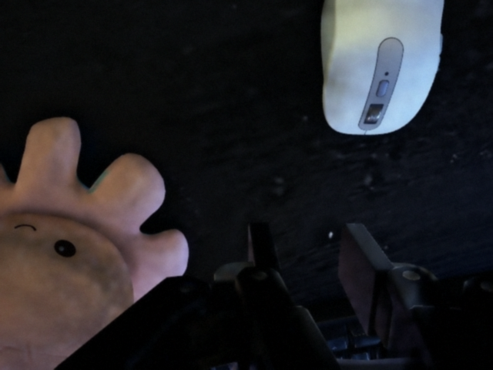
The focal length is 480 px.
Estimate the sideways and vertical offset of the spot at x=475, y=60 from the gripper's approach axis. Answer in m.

right 0.122 m, up 0.057 m

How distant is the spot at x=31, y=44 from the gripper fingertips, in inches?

7.8 in

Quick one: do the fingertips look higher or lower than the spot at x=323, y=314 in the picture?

higher

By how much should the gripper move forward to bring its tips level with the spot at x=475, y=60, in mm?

127 mm

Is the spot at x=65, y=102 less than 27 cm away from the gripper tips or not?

yes

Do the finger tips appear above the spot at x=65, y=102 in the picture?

no

